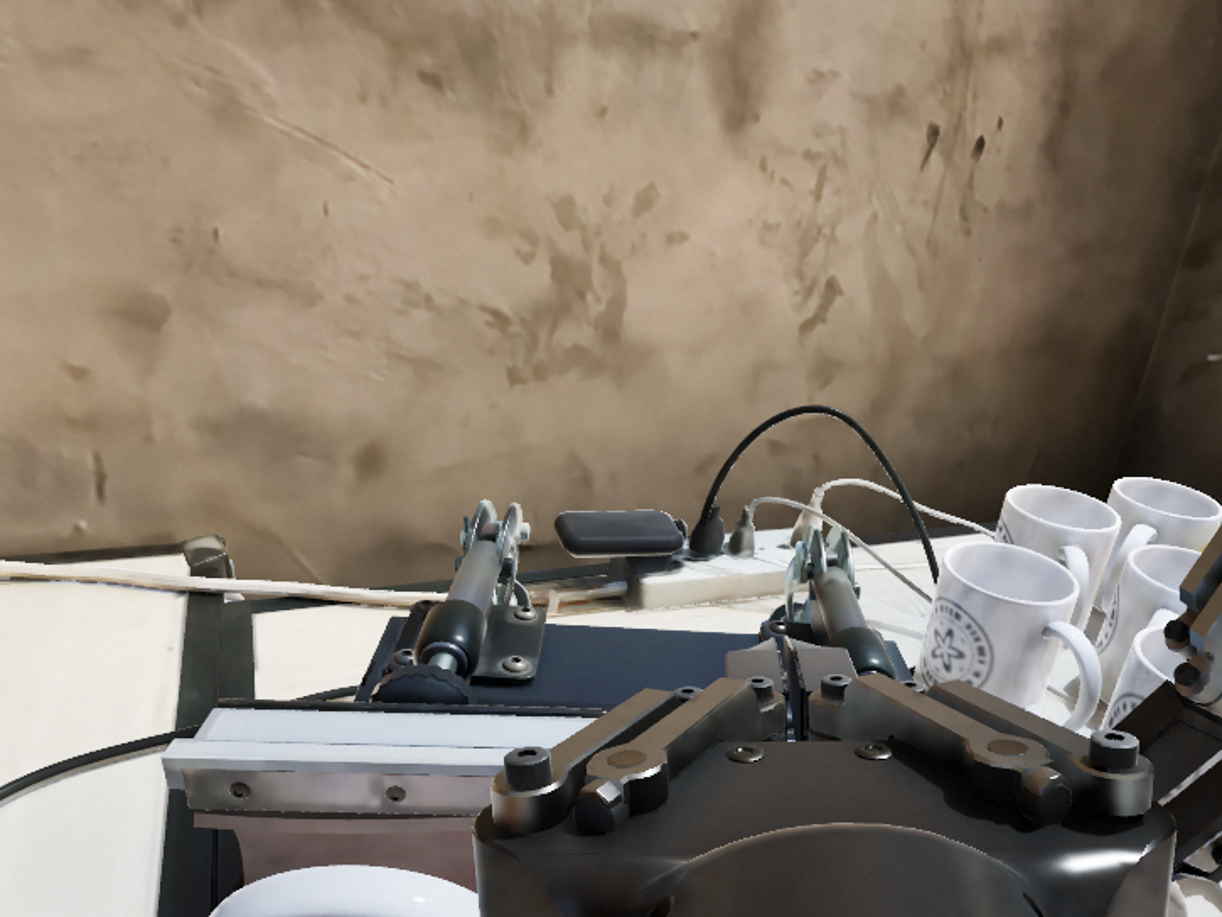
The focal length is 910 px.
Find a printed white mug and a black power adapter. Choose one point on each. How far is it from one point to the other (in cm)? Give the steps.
Printed white mug: at (990, 604), depth ≈ 54.0 cm
Black power adapter: at (619, 541), depth ≈ 64.2 cm
Offset across the image ≈ 23.5 cm
Depth offset = 64.2 − 54.0 = 10.2 cm
Distance = √(offset across the image² + depth offset²) = √(23.5² + 10.2²) = 25.6 cm
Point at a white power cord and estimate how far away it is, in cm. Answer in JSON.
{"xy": [385, 597], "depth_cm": 62.6}
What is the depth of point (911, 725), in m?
0.140
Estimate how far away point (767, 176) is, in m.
0.774
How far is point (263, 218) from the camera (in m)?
0.624
